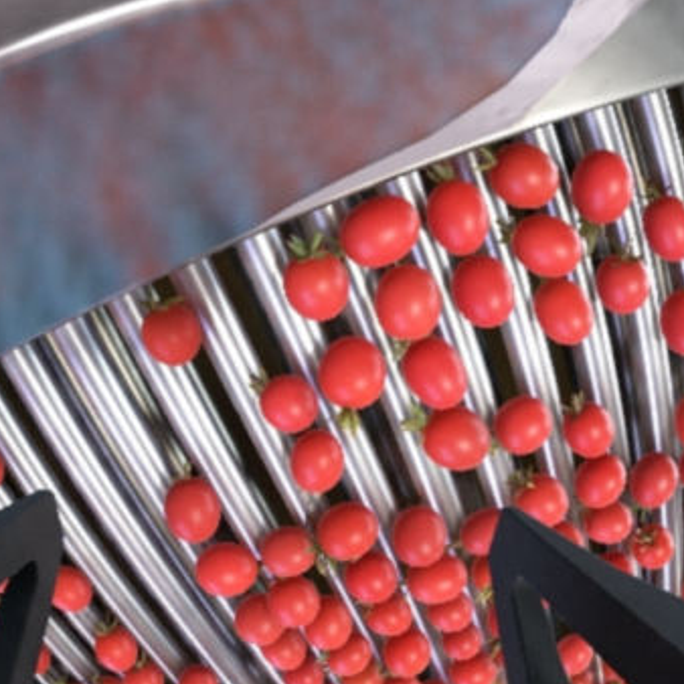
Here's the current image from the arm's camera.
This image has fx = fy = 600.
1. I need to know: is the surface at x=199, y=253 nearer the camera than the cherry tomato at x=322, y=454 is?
yep
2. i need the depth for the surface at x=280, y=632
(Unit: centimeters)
Approximately 28.9 cm.
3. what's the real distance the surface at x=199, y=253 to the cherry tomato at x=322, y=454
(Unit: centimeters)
approx 10.0 cm
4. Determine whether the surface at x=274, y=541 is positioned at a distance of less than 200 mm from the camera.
nope
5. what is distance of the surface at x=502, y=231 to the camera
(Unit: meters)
Around 0.246 m.
